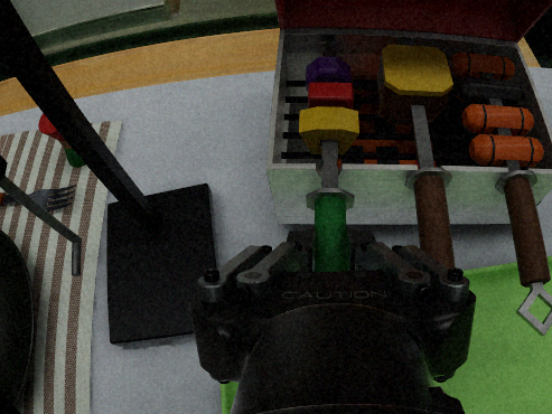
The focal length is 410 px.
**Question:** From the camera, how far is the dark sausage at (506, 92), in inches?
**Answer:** 10.0 inches

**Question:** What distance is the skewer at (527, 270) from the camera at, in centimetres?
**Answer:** 19.9 centimetres

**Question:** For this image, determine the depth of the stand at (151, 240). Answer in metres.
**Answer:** 0.310 metres

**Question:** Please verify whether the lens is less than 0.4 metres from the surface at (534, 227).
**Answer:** Yes

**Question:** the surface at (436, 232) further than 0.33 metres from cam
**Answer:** No

